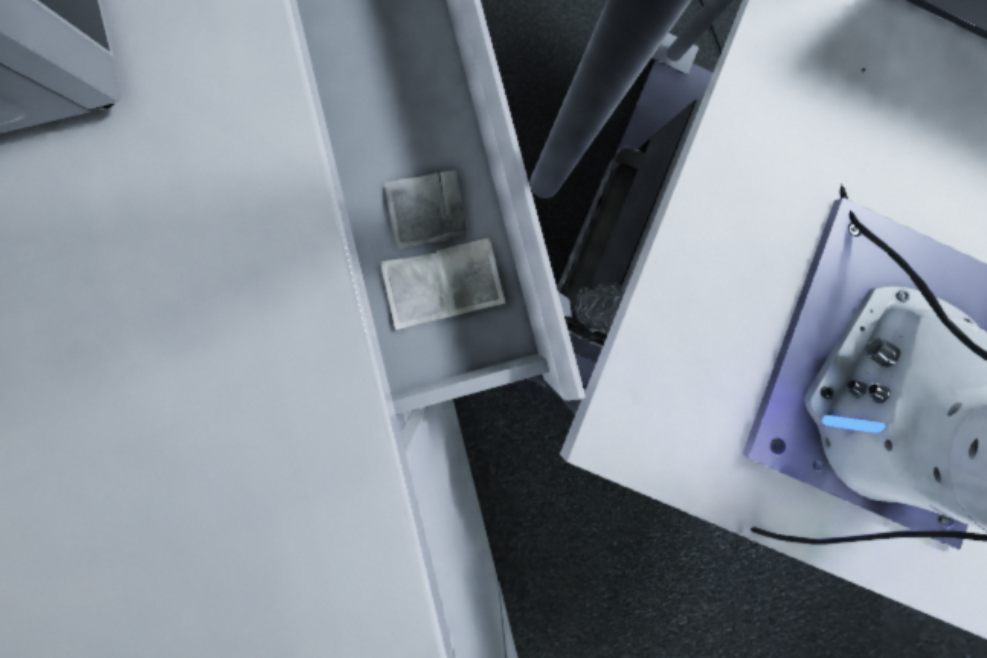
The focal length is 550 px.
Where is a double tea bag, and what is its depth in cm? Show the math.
Pixel: (420, 286)
Endpoints: (387, 295), (497, 270)
Size in pixels = √((497 − 387)² + (295 − 270)²) = 113 px
True size ≈ 12.4 cm
Distance from the camera = focal length × true size ÷ size in pixels = 550 × 12.4 ÷ 113 = 60.4 cm
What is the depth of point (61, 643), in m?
0.391
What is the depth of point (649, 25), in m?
0.240
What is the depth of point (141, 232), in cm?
42.1
